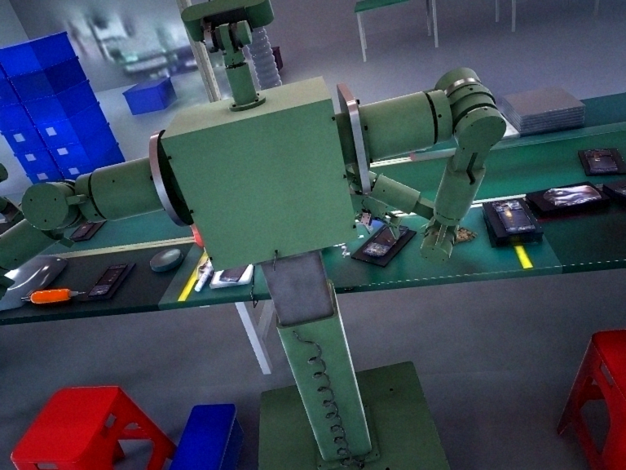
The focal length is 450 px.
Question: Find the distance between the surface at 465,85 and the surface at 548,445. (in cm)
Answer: roughly 131 centimeters

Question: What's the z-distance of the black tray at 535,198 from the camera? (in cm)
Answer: roughly 139 centimeters

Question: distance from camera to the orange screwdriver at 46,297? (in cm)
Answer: roughly 151 centimeters

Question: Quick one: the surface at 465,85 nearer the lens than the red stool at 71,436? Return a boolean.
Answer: true

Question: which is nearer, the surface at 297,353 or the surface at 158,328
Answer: the surface at 297,353

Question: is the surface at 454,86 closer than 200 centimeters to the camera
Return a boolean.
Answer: true

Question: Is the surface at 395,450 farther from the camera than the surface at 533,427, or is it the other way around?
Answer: the surface at 533,427

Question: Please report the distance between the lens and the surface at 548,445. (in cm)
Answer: roughly 152 centimeters

